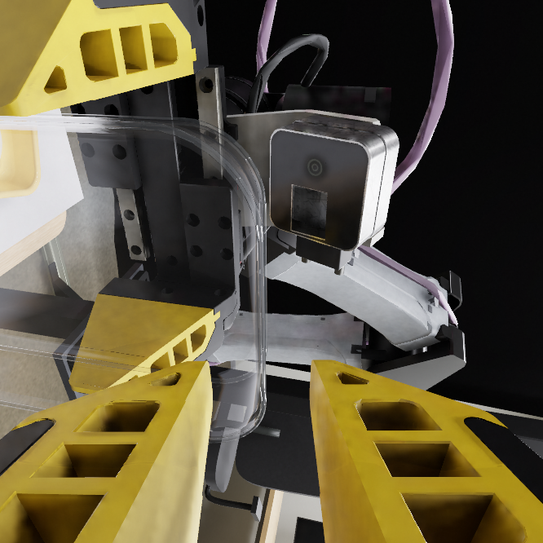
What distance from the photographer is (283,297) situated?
54.05 inches

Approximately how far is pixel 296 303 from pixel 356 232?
1.23 m

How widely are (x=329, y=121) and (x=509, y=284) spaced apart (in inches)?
48.04

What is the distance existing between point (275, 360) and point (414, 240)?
2.734 feet

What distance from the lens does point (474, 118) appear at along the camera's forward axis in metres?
1.05

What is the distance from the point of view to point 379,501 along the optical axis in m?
0.05

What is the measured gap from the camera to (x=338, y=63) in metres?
1.08

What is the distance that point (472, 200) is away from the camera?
3.690 ft

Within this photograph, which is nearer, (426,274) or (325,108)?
(325,108)

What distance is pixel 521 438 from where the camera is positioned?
3.862ft

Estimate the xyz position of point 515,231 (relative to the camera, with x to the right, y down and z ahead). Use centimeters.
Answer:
(65.0, -10.6, 112.9)

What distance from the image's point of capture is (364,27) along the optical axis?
103.6cm

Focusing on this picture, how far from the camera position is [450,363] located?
14.78 inches

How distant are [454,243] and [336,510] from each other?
1.23 metres

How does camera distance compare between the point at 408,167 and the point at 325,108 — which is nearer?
the point at 408,167

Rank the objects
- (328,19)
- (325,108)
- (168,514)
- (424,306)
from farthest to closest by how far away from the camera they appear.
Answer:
(328,19)
(424,306)
(325,108)
(168,514)

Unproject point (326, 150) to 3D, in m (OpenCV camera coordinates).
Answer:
(0.019, -0.041, 0.144)

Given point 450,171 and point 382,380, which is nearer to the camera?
point 382,380

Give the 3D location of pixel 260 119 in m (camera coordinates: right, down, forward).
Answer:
(-0.005, -0.065, 0.179)

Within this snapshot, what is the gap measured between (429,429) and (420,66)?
115.5 cm

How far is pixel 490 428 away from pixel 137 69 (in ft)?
0.40

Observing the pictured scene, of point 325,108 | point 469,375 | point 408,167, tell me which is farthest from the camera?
point 469,375

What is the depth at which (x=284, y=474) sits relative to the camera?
5.956 feet
